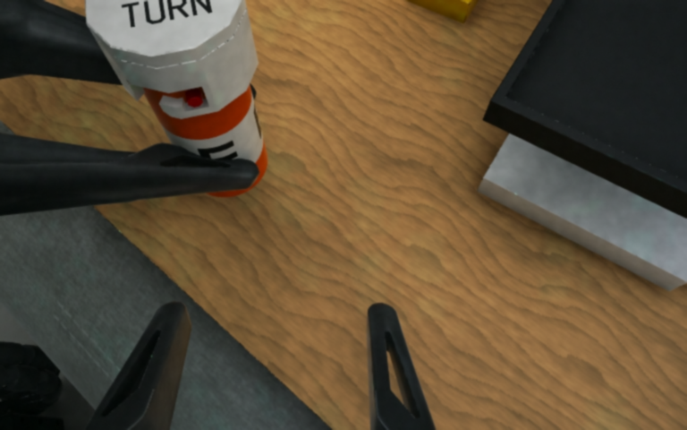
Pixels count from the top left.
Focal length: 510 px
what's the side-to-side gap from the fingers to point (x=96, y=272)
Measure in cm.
Left by 10.2 cm.

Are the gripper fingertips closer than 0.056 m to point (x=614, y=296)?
No.

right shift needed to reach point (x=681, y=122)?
Yes.

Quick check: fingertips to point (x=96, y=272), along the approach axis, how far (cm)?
Roughly 9.0 cm.

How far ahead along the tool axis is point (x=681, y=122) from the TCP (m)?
Roughly 0.047 m.

